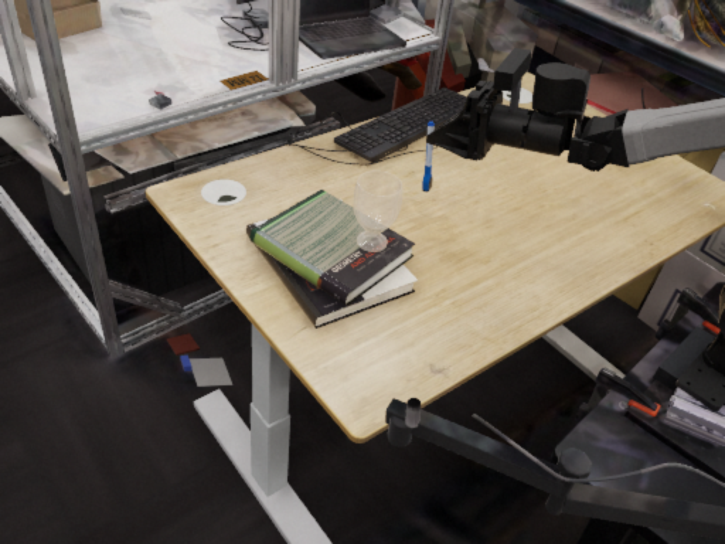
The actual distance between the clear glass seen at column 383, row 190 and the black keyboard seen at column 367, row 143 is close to 0.41 m.
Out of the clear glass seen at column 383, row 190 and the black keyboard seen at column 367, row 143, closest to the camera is the clear glass.
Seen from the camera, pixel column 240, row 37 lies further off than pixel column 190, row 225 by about 0.70 m.
